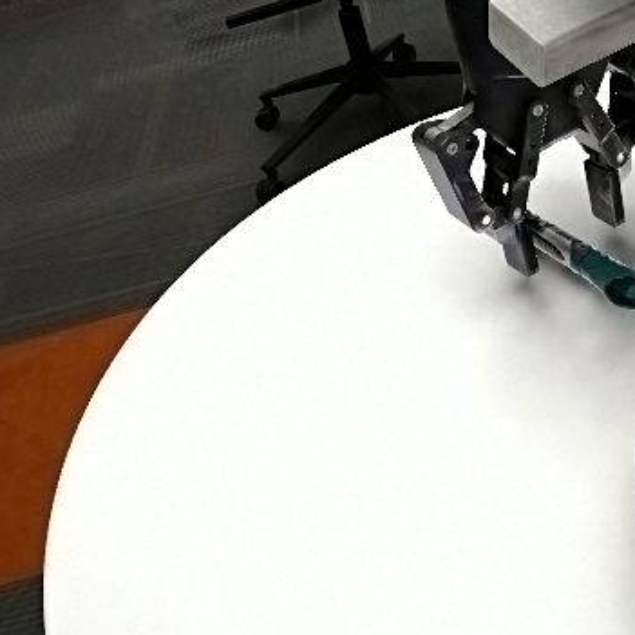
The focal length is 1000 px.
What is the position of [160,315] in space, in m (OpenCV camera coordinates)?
(-0.092, -0.003, 0.622)

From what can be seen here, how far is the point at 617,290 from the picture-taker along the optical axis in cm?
50.6

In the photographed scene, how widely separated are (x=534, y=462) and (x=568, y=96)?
0.18 meters

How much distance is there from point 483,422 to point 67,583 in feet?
0.64

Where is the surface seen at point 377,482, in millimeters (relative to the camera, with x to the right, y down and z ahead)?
(28, 74, 466)

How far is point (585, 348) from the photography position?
492 millimetres

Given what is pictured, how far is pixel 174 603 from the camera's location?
1.471ft

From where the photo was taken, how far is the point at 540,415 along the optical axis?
46.7 centimetres

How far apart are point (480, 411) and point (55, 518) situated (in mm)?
207

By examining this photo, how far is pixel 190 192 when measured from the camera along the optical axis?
2.37 metres

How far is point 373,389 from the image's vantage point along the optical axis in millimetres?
514

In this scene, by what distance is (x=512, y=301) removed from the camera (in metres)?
0.54

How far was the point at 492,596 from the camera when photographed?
15.80 inches

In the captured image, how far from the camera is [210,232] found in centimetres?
219.3

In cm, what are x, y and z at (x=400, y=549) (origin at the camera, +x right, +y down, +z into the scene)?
(3.6, 9.6, 43.3)
